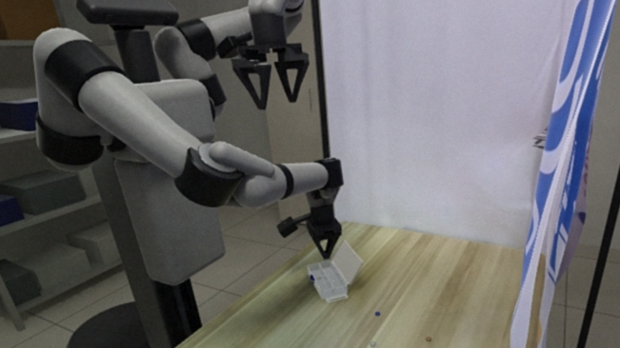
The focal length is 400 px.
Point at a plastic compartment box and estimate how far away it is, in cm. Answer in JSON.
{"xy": [321, 275], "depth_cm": 100.0}
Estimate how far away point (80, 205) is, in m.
2.246
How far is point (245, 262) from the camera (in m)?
2.632
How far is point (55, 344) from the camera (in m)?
1.953
